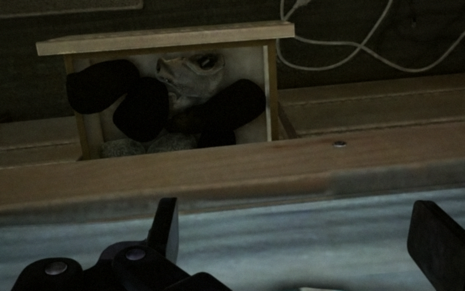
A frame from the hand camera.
* **alignment offset from the tool axis to point (41, 208):** Left by 20.7 cm, down by 11.0 cm
* **point (258, 183) distance from fingertips:** 24.5 cm
* **point (398, 238) L-R distance from jaws:** Right by 10.2 cm
* **Image up/down needed from the gripper's centerline for point (398, 238):** Down
* **point (41, 208) depth estimate:** 42.0 cm
